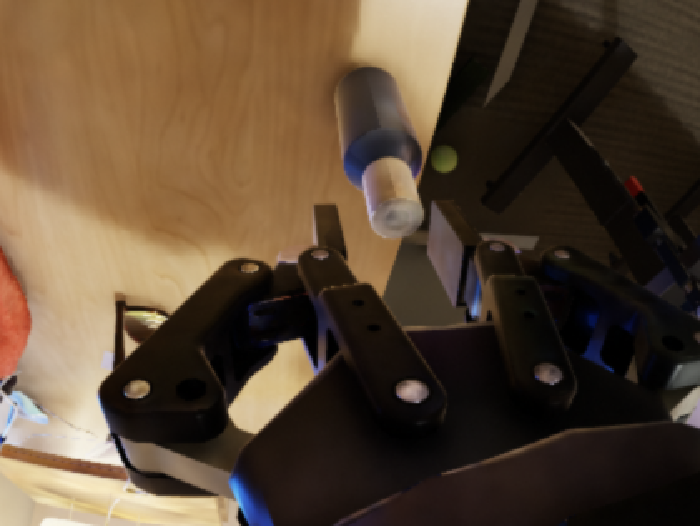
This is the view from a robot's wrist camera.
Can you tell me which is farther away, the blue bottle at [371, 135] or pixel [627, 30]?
pixel [627, 30]

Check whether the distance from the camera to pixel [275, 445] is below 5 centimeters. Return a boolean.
false

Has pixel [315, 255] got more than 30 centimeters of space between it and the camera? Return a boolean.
false

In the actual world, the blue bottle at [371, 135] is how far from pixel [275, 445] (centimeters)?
14.9 centimeters

